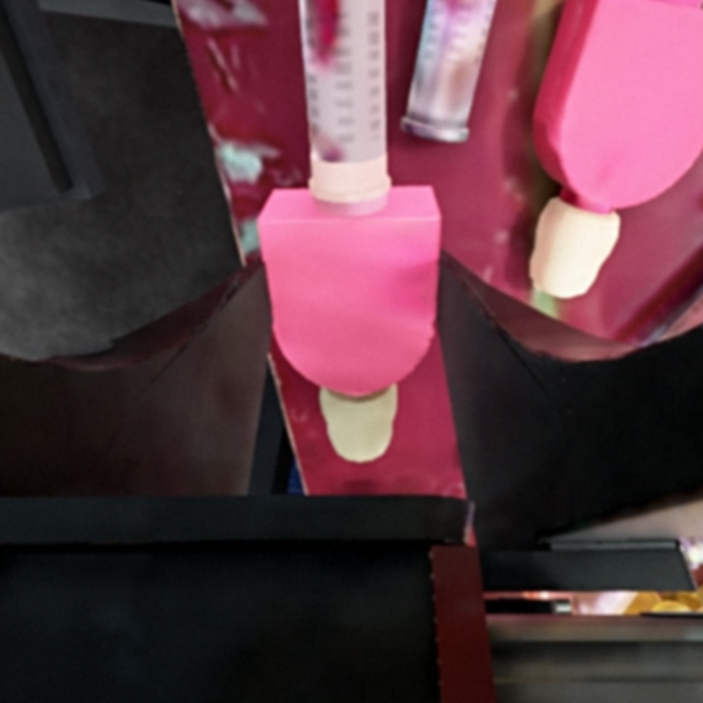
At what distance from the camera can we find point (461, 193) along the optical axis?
18.1cm

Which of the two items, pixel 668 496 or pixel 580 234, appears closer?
pixel 668 496

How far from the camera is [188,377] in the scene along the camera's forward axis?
0.286ft

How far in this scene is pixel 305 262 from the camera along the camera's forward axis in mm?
135

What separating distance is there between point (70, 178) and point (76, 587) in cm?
19.0

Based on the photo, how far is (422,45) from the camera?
0.453 feet

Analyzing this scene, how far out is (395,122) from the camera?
0.166m

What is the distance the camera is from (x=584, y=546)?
0.077m

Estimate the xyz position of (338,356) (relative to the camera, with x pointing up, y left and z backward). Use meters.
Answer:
(0.002, 0.004, -0.156)

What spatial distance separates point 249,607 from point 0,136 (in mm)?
195

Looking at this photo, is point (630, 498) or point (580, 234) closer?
point (630, 498)

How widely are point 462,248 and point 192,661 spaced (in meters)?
0.184

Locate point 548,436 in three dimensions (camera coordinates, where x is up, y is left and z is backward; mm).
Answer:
(-10, -26, -68)

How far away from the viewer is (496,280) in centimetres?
20.3

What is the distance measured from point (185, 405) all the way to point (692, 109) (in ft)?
0.553

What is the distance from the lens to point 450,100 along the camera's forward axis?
0.462ft

